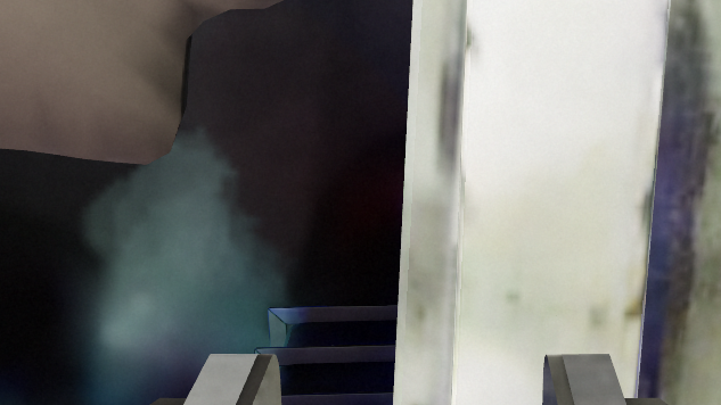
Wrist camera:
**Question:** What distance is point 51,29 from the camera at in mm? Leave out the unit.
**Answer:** 415

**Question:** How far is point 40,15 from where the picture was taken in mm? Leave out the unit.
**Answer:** 412

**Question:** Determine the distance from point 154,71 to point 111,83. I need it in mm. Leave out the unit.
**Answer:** 15

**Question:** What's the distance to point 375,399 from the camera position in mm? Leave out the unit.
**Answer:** 924

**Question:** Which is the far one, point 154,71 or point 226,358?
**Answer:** point 154,71

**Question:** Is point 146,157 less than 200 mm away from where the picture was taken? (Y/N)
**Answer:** N

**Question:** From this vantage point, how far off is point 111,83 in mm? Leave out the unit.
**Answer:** 432

